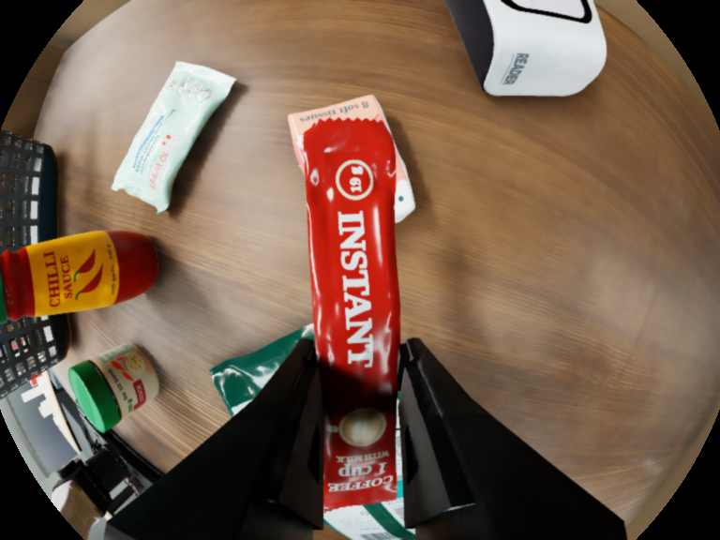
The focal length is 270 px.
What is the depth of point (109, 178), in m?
0.19
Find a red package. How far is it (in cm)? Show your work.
Location: (346, 215)
Edge pixels: (313, 316), (400, 311)
Apparent size = sqrt((400 - 313)^2 + (316 - 311)^2) = 87 px
Real size ≈ 2.7 cm
Distance from the camera = focal length * real size / apparent size = 270 * 2.7 / 87 = 8.4 cm
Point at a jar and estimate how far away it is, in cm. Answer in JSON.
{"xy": [120, 362], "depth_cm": 16.5}
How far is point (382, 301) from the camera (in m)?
0.08
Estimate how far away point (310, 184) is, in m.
0.08
